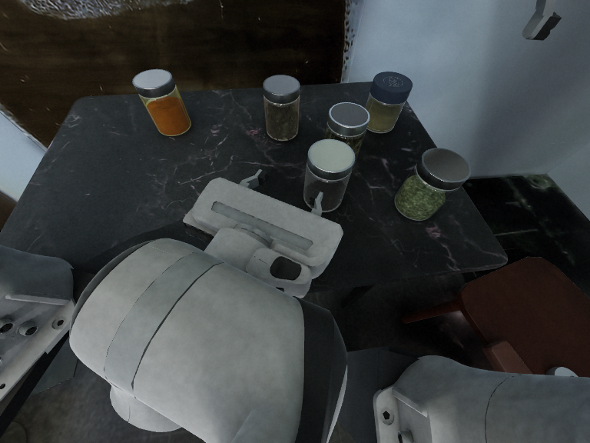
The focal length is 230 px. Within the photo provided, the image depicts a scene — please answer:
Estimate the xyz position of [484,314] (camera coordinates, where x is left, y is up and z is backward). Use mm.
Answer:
(-530, -261, -645)

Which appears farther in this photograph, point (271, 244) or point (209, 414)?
point (271, 244)

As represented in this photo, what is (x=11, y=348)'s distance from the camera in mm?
288

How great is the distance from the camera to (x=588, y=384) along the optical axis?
0.14m

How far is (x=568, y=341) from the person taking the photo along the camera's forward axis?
617 mm

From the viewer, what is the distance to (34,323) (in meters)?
0.30

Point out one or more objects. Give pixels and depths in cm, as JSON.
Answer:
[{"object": "large glass jar", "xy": [277, 120], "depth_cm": 51.3}]

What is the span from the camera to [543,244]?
1258 millimetres

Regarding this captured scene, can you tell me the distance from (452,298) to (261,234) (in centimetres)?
119.0

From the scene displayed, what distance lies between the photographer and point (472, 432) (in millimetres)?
185

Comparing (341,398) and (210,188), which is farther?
(210,188)

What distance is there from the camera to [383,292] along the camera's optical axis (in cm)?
109.7

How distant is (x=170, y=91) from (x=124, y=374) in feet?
1.77

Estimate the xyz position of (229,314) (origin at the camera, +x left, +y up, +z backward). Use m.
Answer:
(0.037, -0.053, -0.131)

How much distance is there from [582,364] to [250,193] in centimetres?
93.3

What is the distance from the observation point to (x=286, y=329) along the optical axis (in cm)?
13.3

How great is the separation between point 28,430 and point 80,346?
1259 millimetres

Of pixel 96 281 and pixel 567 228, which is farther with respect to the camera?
pixel 567 228
